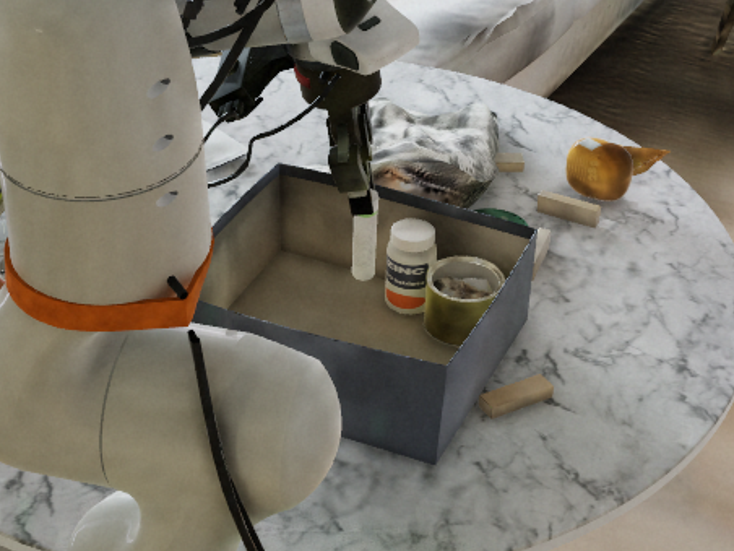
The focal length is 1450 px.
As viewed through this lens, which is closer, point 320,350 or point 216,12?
point 216,12

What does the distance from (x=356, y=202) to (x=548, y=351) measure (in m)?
0.300

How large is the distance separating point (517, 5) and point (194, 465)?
247.2 cm

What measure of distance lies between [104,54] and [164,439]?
247 mm

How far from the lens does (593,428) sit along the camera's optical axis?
143.3cm

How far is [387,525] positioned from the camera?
4.307ft

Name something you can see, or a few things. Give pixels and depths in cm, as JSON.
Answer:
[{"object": "wooden block", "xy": [505, 397], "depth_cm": 144.6}, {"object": "white pill bottle", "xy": [410, 290], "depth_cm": 156.1}]

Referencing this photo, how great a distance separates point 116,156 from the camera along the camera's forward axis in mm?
731

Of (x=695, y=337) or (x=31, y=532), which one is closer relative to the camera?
(x=31, y=532)

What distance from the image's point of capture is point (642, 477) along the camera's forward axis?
1.375m

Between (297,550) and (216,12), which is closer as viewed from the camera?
(216,12)

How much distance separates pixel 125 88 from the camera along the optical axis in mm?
716

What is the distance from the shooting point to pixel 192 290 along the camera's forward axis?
31.36 inches

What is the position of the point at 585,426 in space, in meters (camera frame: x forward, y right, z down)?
(1.435, 0.218, 0.150)

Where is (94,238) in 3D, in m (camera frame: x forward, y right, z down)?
(0.758, -0.141, -0.019)

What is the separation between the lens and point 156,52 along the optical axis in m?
0.721

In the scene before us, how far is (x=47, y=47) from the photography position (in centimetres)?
70.0

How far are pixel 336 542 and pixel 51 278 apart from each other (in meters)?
0.581
